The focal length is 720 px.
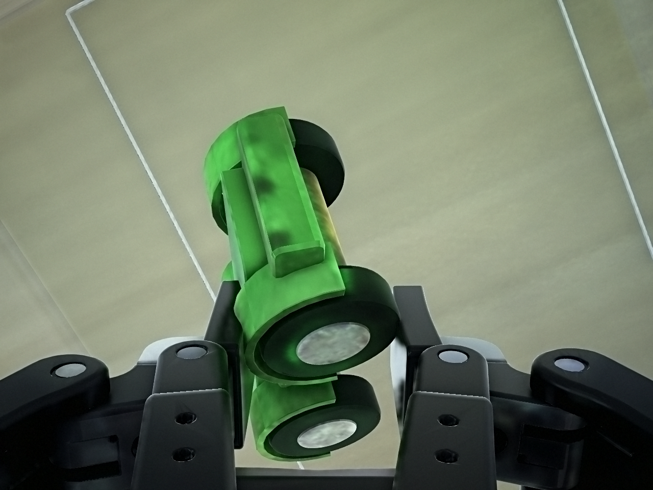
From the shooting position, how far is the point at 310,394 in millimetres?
168

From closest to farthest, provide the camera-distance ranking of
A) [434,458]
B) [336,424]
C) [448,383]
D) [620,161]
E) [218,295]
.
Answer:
[434,458] < [448,383] < [218,295] < [336,424] < [620,161]

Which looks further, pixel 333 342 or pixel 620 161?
pixel 620 161

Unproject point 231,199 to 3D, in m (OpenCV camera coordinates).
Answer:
(-0.019, -0.009, 0.146)

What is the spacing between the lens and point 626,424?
0.336 feet

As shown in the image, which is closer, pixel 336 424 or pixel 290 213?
pixel 290 213

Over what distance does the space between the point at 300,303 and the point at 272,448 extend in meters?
0.071

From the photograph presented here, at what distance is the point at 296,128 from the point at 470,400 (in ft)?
0.266

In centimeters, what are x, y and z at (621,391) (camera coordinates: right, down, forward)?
(4.4, 2.2, 10.7)

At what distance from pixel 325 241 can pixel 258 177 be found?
0.021 metres

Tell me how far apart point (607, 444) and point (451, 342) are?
0.033m

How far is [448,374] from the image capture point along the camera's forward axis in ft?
0.381

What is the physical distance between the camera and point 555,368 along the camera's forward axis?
115mm

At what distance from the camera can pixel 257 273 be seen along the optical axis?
138 mm

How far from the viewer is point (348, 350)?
0.481ft

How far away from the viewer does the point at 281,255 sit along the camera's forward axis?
12.9 centimetres

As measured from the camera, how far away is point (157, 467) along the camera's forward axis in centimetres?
8.3
